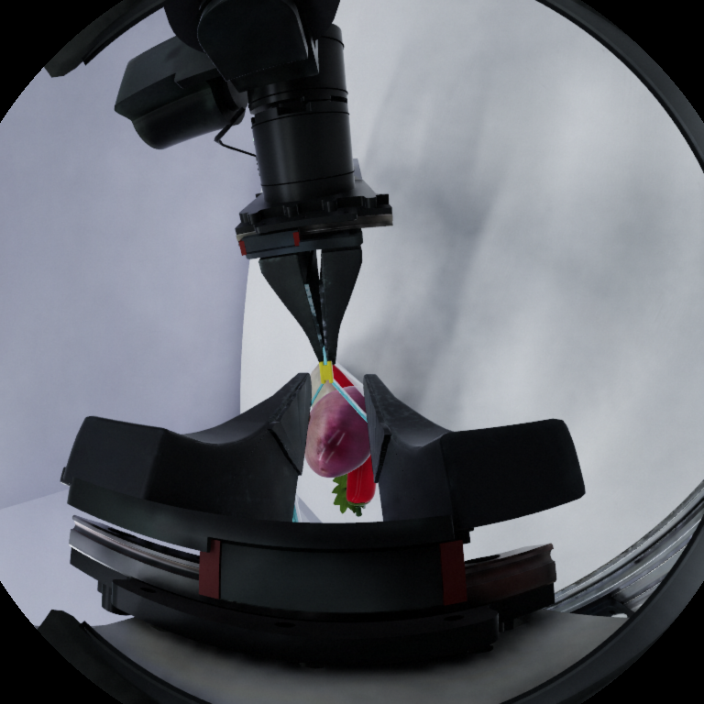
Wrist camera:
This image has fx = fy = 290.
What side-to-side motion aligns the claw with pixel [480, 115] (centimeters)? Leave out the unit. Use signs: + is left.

-13.0

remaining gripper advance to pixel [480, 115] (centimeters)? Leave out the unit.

20.3

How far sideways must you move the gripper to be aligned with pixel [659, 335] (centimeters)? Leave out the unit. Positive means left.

-24.2

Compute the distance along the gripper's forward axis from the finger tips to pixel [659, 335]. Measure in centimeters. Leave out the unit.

0.5

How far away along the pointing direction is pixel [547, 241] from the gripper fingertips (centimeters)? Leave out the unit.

10.0

